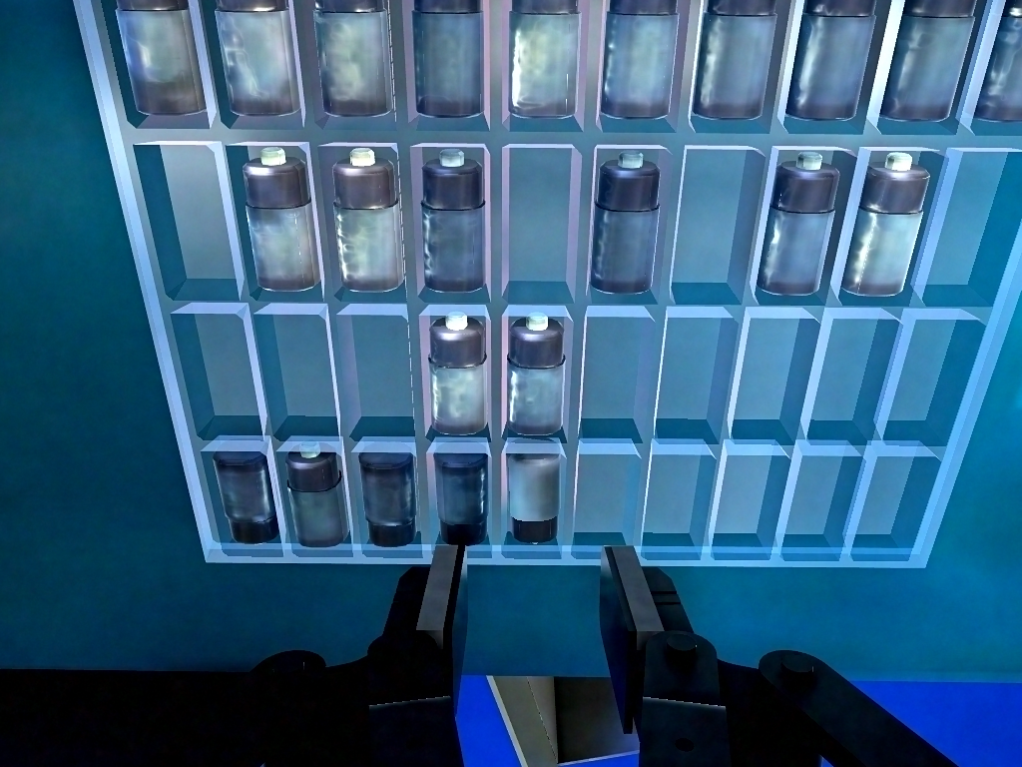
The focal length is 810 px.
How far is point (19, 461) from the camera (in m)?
0.193
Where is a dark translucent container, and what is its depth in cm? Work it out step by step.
Position in the image: (378, 483)
Opposite edges: (363, 501), (416, 497)
Span in the image = √((416 − 363)² + (501 − 497)²) = 53 px
Physical span ≈ 1.2 cm
Distance = focal length × physical span / span in the image = 810 × 1.2 / 53 = 18.3 cm
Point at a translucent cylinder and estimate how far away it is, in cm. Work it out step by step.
Position in the image: (447, 86)
Opposite edges: (413, 59), (484, 58)
Span in the image = √((484 − 413)² + (59 − 58)²) = 71 px
Physical span ≈ 1.2 cm
Distance = focal length × physical span / span in the image = 810 × 1.2 / 71 = 13.7 cm
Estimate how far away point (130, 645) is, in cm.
22.4
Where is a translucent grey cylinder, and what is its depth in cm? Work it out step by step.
Position in the image: (293, 268)
Opposite edges: (272, 146), (289, 291)
Span in the image = √((289 − 272)² + (291 − 146)²) = 146 px
Physical span ≈ 2.7 cm
Distance = focal length × physical span / span in the image = 810 × 2.7 / 146 = 15.0 cm
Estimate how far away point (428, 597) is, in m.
0.159
